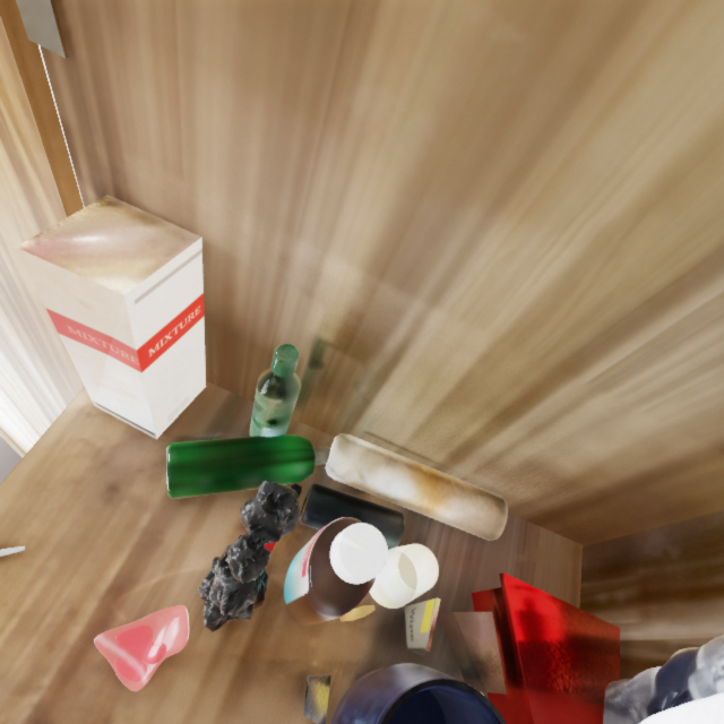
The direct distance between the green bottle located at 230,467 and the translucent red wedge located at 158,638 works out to 125 mm.
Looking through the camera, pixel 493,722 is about 268 mm away.
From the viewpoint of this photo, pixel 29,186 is 313 mm away.
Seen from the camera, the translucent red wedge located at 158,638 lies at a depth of 326 mm.
